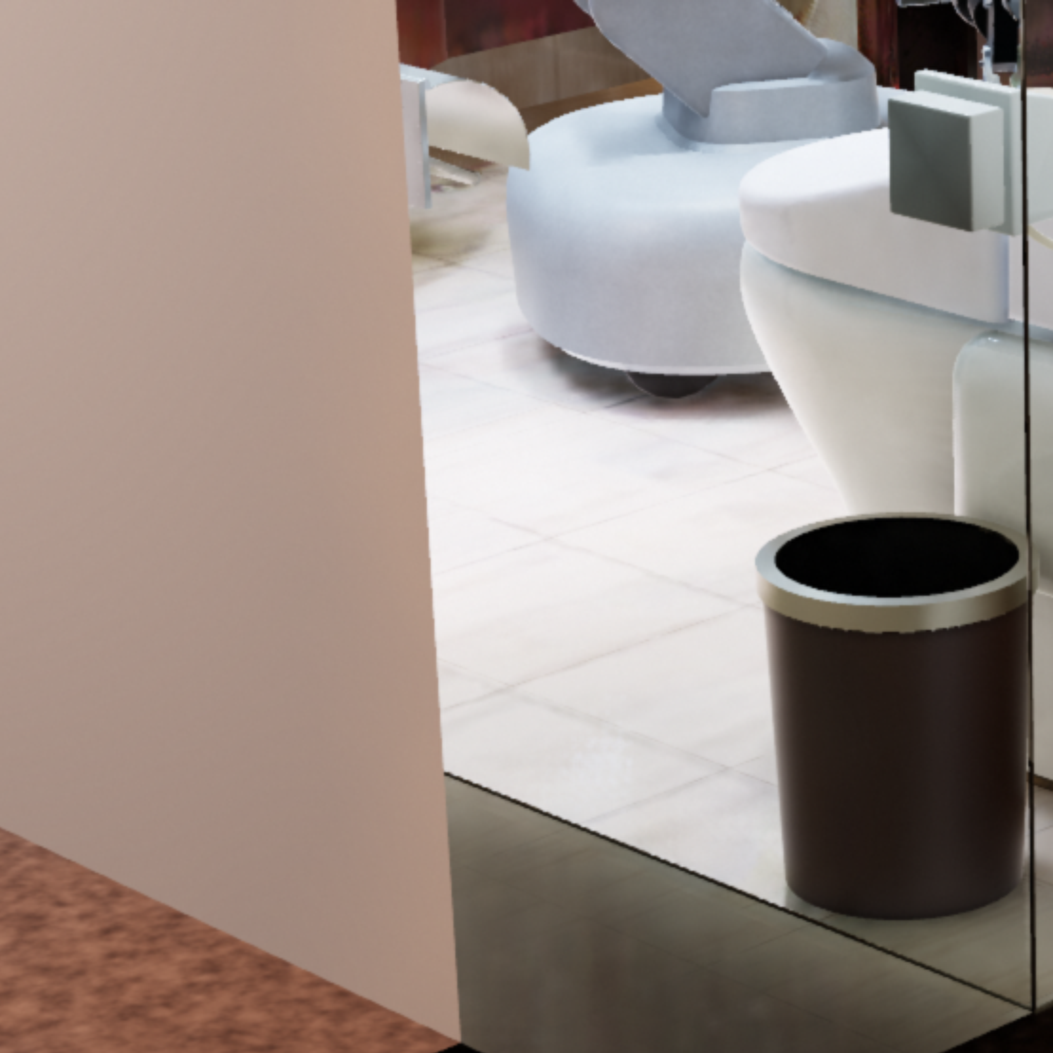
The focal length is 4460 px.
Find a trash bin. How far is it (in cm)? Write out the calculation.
Position in the image: (913, 769)
Edge pixels: (889, 512), (896, 919)
Size in the image = sqrt((896 - 889)^2 + (919 - 512)^2) = 407 px
Real size: about 35.1 cm
Distance = focal length * real size / size in the image = 4460 * 35.1 / 407 = 384.6 cm
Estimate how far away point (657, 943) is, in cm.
361.5
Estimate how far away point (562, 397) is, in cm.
502.8
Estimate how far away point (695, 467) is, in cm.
477.7
